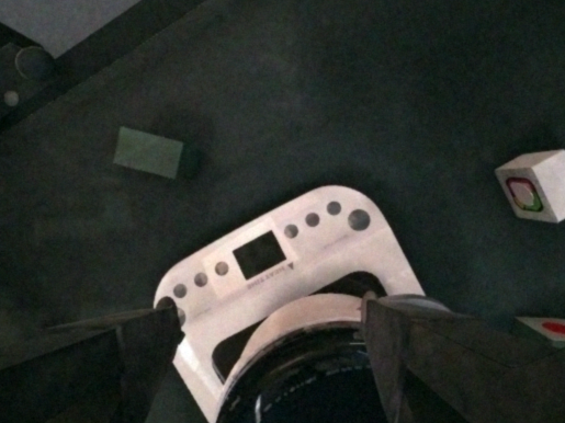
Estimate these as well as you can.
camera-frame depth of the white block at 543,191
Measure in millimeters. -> 191 millimeters
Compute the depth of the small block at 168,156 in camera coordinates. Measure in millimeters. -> 194 millimeters
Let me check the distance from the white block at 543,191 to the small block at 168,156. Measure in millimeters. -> 214 millimeters
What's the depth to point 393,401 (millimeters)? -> 68 millimeters
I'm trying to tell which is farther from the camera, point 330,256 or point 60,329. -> point 330,256
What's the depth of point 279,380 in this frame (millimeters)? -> 131 millimeters
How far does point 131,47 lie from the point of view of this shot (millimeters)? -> 227 millimeters
